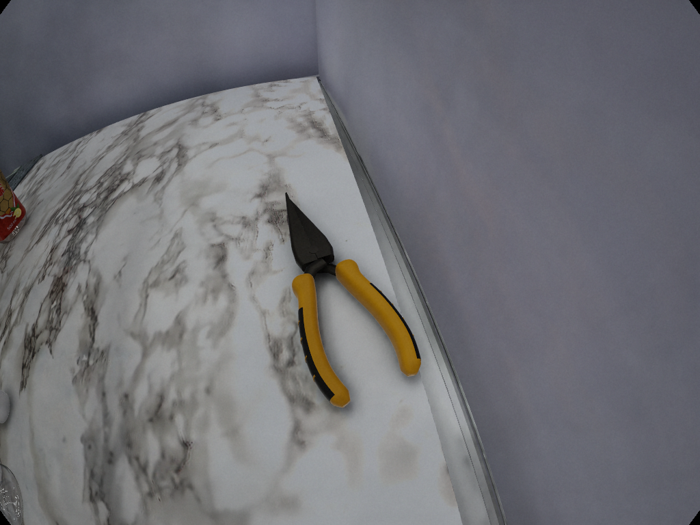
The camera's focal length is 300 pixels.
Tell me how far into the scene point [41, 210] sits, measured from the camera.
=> 264 mm
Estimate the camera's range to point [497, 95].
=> 91 mm
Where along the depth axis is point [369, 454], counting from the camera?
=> 129 mm
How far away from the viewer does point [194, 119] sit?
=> 383 mm
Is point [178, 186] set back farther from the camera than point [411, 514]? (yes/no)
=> Yes
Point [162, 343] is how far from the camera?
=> 163 mm
